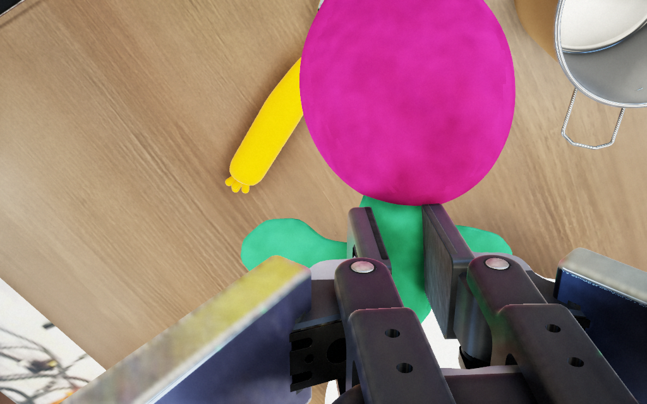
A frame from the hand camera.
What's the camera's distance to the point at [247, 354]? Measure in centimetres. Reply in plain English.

The camera sees the point at [247, 354] at a depth of 10.6 centimetres.

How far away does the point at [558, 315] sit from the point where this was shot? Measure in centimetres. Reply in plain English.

In this image, the depth of the point at [558, 315] is roughly 10.4 centimetres.

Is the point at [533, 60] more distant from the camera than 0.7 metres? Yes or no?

no

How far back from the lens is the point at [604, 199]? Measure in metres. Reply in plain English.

The camera is separated from the point at [604, 199] by 0.394 metres.

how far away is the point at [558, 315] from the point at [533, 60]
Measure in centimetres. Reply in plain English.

The vector from the point at [533, 60] to the point at [558, 315] has a length of 26.6 centimetres.

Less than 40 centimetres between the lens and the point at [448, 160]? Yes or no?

yes

